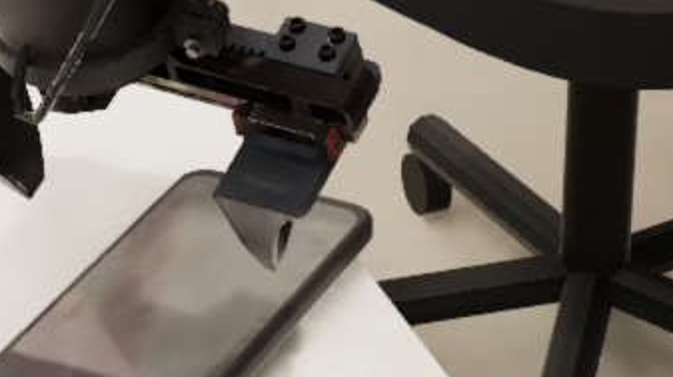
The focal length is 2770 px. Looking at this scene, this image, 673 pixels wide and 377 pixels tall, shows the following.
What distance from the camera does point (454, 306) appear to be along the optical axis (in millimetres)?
2119

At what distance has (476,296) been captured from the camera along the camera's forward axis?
211.8cm

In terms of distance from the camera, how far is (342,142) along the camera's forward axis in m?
0.810

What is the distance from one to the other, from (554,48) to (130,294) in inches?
33.80

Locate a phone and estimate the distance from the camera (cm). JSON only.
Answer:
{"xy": [114, 368], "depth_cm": 88.5}

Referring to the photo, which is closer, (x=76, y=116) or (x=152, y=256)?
(x=152, y=256)

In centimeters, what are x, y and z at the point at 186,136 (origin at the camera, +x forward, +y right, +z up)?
(103.5, -5.6, 1.9)

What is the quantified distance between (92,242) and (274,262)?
12.0cm

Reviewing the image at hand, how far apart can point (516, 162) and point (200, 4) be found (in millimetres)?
1722

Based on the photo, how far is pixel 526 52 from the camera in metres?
1.761

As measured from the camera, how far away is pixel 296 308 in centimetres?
91.8

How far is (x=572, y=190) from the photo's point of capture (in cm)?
208.1

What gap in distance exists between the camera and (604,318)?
81.93 inches

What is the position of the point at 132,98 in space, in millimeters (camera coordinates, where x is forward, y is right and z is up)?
(1061, -78, 34)

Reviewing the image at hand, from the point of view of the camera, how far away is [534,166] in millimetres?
2506

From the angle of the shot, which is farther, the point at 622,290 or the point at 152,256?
the point at 622,290

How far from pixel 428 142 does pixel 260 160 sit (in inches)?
61.01
